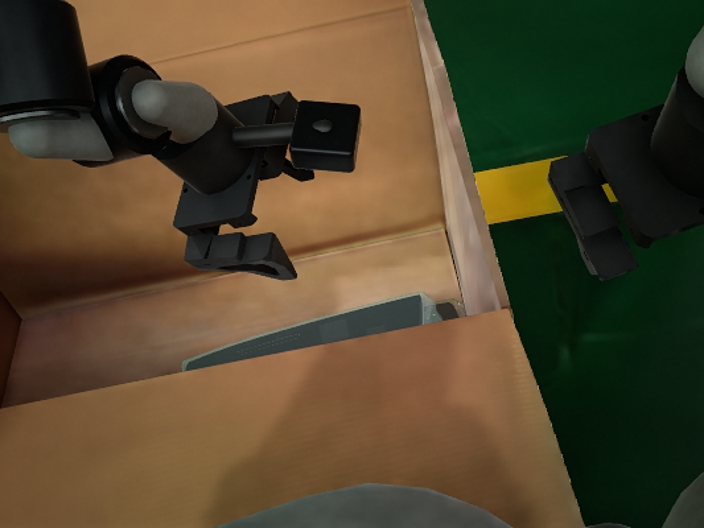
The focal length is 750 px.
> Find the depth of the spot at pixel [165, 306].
0.933 m
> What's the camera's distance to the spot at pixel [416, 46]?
0.743 m
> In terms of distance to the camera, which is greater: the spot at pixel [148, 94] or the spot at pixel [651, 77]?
the spot at pixel [651, 77]
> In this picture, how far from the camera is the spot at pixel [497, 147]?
1.039 m
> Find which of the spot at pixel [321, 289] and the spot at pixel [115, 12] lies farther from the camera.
the spot at pixel [321, 289]
